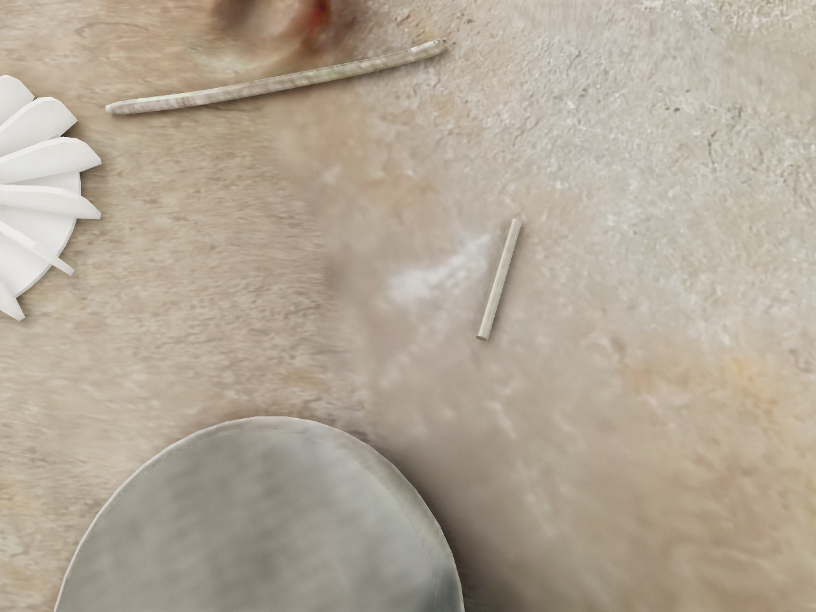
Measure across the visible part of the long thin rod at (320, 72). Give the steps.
True size ≈ 13.1 cm
Edges: (109, 113), (447, 48)
Size in the image = sqrt((447 - 109)^2 + (113 - 48)^2) = 344 px
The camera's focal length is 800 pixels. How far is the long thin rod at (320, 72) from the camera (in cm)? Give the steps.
Depth = focal length * true size / size in the image = 800 * 13.1 / 344 = 30.5 cm
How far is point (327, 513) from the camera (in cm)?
21.5
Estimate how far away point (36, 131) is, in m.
0.301
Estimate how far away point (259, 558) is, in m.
0.212
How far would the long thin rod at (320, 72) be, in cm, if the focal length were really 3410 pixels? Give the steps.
Depth = focal length * true size / size in the image = 3410 * 13.1 / 344 = 129.9 cm
